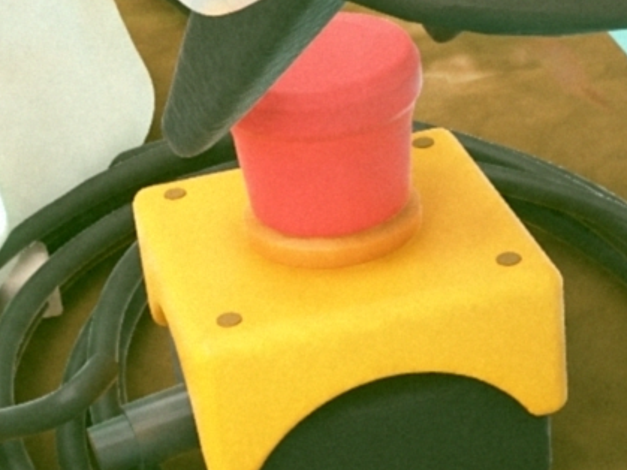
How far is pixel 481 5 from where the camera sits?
0.610 ft

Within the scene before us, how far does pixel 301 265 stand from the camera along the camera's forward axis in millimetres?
382

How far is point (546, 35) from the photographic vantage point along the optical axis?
0.627ft

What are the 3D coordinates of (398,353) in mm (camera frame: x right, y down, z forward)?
(17, 23, 370)

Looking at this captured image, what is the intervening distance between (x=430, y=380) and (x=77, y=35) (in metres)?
0.150

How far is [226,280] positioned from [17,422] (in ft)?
0.168

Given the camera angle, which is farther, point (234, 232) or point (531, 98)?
point (531, 98)

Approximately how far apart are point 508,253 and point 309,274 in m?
0.040

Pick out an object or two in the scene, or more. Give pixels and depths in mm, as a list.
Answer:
- yellow emergency stop box (385, 313): 366 mm

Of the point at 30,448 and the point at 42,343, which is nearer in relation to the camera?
the point at 30,448

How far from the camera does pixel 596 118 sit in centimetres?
52.6

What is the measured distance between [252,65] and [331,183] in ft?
0.208

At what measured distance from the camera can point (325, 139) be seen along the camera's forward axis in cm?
36.5

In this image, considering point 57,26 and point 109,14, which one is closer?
point 57,26

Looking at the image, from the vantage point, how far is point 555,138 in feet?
1.705

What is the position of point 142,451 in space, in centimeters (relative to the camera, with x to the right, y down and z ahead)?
(-3.6, 4.5, 39.5)

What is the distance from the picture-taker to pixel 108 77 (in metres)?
0.493

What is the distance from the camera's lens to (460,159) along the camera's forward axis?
41.8 cm
